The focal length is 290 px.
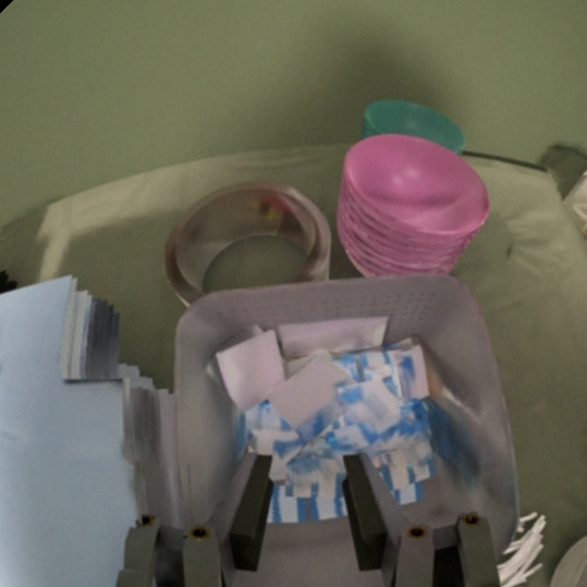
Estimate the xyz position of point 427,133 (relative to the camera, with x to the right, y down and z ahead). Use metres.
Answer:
(0.115, -0.143, 0.213)

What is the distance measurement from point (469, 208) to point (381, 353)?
0.328 ft

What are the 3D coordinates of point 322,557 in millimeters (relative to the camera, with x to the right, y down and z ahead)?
(13, 132, 105)

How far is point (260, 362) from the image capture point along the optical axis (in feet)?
0.480

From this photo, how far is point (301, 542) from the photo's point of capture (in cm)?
12.0

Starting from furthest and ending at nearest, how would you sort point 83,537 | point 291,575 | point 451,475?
point 451,475 → point 291,575 → point 83,537

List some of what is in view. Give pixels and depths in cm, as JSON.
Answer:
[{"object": "pink bowl", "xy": [435, 179], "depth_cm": 16.2}, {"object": "small flat rectangle", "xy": [411, 377], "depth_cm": 15.1}, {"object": "small striped packet", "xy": [321, 473], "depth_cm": 13.2}]

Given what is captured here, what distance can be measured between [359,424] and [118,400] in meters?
0.118

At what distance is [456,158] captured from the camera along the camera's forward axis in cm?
14.5

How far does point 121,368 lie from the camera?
14.3 centimetres

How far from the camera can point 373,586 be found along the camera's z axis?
7.1cm

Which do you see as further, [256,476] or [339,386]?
[339,386]

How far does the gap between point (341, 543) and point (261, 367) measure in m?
0.110

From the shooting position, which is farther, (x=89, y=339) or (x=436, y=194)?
(x=436, y=194)

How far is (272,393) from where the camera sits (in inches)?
6.02

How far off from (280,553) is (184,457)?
0.286 ft

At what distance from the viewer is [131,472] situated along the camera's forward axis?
67 millimetres

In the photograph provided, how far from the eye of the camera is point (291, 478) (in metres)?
0.134
